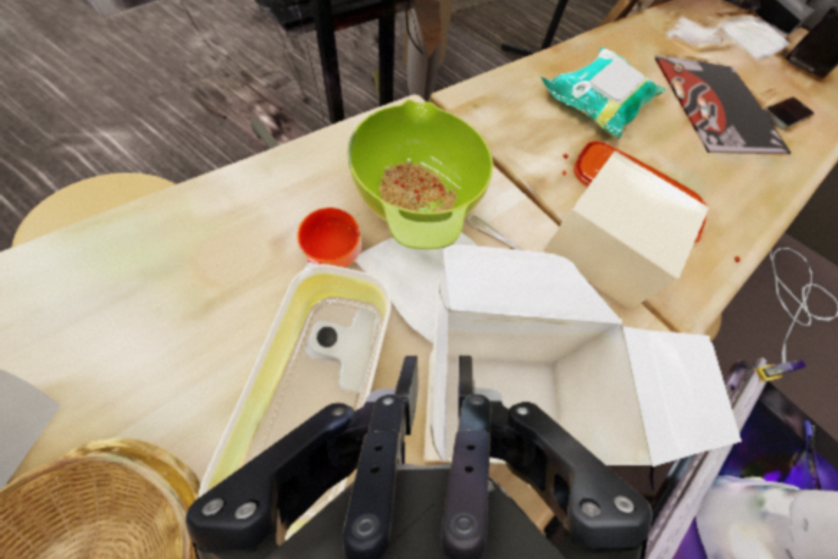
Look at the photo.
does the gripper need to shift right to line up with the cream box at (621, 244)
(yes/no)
Yes
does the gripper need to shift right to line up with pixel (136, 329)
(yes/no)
No
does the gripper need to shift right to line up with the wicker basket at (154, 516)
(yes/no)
No
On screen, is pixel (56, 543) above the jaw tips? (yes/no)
No
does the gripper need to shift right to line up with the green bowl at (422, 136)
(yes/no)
No
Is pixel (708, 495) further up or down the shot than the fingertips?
Down
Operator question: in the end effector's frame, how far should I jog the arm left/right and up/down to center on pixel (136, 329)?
Left by 335 mm, then down by 63 mm
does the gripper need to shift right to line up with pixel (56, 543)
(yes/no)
No
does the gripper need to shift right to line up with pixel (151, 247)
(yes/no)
No
